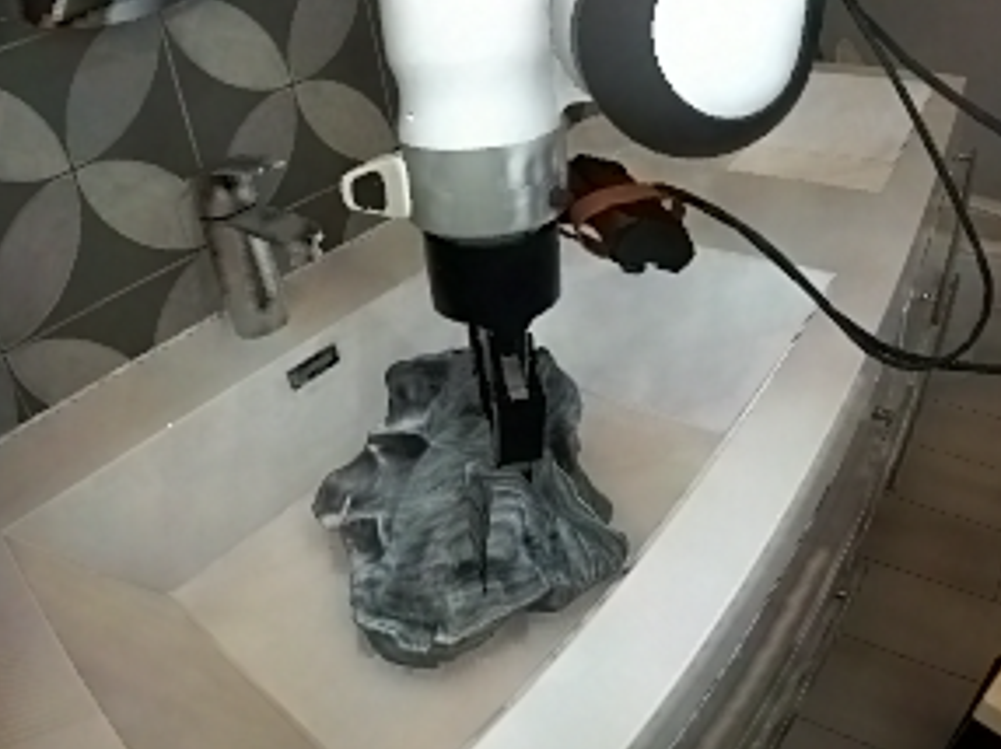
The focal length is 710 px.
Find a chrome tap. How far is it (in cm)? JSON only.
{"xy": [243, 239], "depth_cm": 54.5}
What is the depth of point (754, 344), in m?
0.539
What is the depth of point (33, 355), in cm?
51.7
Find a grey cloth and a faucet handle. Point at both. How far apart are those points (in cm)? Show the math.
Grey cloth: pixel (425, 554), depth ≈ 41.8 cm
Faucet handle: pixel (208, 183), depth ≈ 51.9 cm
Offset across the image ≈ 29.3 cm
Depth offset = 51.9 - 41.8 = 10.1 cm
Total distance = √(offset across the image² + depth offset²) = √(29.3² + 10.1²) = 31.0 cm
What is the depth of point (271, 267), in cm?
57.4
